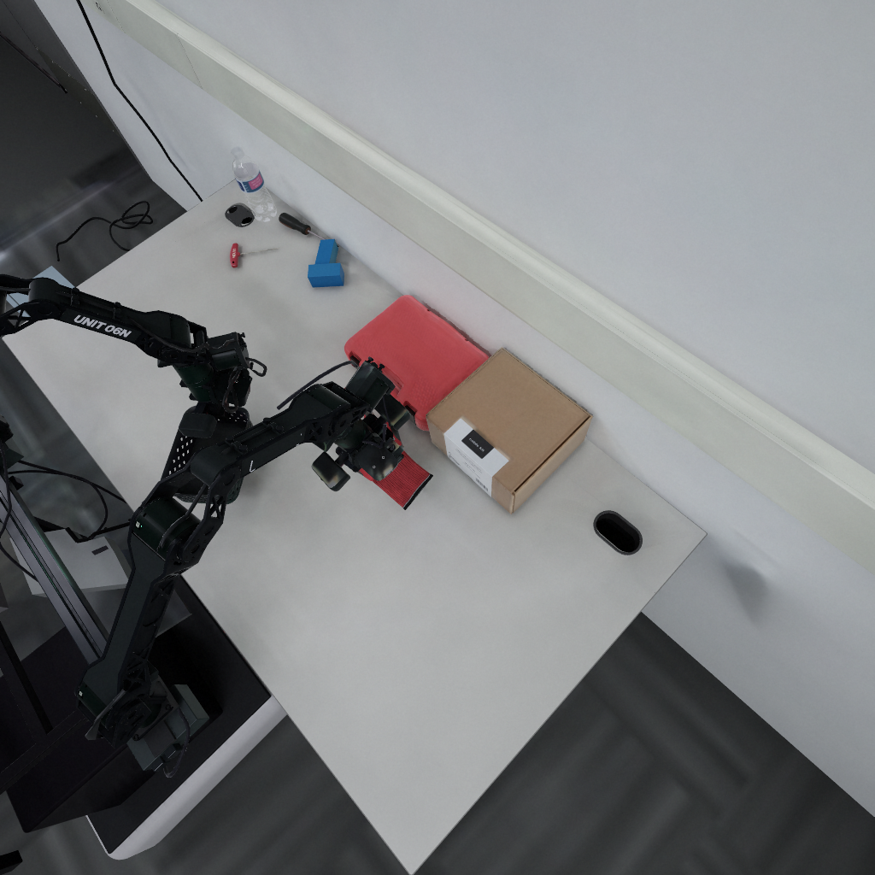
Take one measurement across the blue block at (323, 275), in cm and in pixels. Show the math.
Real size ≈ 8.9 cm
Edges: (307, 276), (344, 274)
Size in the image = √((344 − 307)² + (276 − 274)²) = 37 px
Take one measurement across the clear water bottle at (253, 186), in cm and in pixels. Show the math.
Real size ≈ 17.4 cm
Edges: (239, 159), (270, 220)
Size in the image = √((270 − 239)² + (220 − 159)²) = 68 px
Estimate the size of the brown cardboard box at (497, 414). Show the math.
Real size ≈ 25.5 cm
Edges: (463, 381), (555, 470)
Size in the image = √((555 − 463)² + (470 − 381)²) = 128 px
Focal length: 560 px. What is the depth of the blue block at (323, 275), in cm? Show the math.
Distance from the camera = focal length × real size ÷ size in the image = 560 × 8.9 ÷ 37 = 134.7 cm
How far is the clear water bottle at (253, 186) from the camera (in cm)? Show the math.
Distance from the camera = focal length × real size ÷ size in the image = 560 × 17.4 ÷ 68 = 143.3 cm
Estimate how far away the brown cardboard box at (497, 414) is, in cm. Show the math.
Distance from the camera = focal length × real size ÷ size in the image = 560 × 25.5 ÷ 128 = 111.6 cm
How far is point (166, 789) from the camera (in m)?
1.394
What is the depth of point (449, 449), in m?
1.124
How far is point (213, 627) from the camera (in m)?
1.550
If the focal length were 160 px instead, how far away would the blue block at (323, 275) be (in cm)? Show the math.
Distance from the camera = focal length × real size ÷ size in the image = 160 × 8.9 ÷ 37 = 38.5 cm
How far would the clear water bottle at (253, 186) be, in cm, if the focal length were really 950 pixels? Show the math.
Distance from the camera = focal length × real size ÷ size in the image = 950 × 17.4 ÷ 68 = 243.1 cm
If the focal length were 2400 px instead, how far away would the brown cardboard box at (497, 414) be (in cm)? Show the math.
Distance from the camera = focal length × real size ÷ size in the image = 2400 × 25.5 ÷ 128 = 478.1 cm
